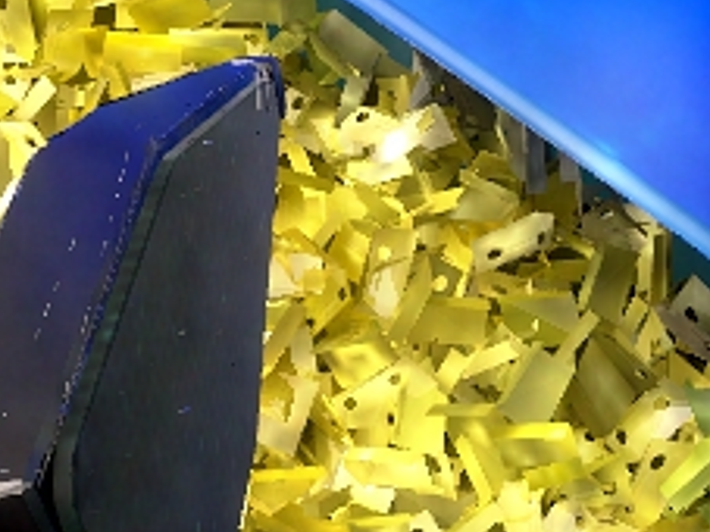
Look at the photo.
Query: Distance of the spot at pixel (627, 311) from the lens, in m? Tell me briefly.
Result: 0.164 metres from the camera.
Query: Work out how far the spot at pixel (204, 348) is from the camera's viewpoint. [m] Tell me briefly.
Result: About 0.082 metres from the camera.
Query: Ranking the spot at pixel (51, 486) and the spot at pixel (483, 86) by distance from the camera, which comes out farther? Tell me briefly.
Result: The more distant is the spot at pixel (483, 86).
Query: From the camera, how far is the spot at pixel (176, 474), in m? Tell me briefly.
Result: Maybe 0.076 metres.
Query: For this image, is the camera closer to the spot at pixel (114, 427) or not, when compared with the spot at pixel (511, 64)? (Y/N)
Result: Y
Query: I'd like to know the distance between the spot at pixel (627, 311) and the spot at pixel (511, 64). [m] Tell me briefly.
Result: approx 0.039 metres
